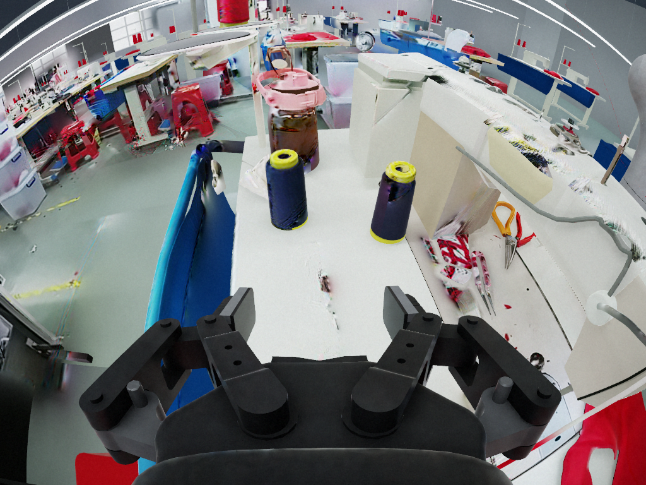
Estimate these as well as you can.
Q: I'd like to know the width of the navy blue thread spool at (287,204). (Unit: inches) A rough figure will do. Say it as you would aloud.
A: two inches
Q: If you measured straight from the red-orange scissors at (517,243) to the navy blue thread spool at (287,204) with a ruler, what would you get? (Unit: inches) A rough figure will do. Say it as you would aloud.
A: fourteen inches
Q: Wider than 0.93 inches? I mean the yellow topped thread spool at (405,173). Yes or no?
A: yes
